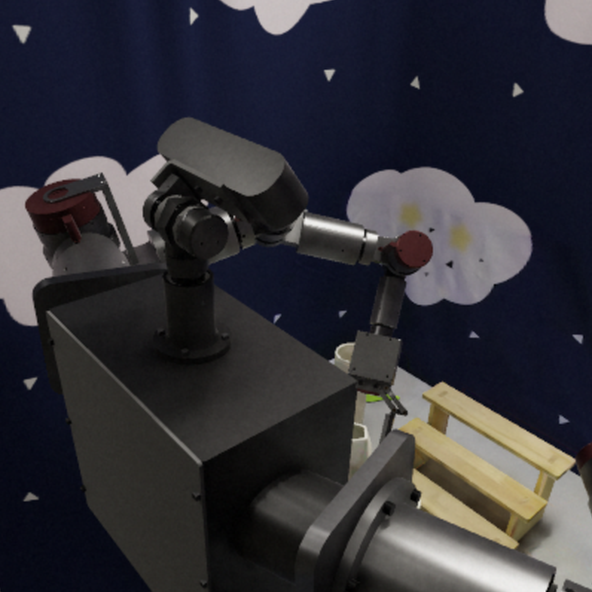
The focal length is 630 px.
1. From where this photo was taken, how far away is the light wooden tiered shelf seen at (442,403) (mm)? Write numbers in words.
one thousand two hundred thirty-nine millimetres
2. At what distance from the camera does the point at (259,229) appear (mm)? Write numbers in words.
one thousand thirty-six millimetres
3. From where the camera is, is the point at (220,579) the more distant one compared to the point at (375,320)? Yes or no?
no
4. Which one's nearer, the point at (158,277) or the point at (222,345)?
the point at (222,345)
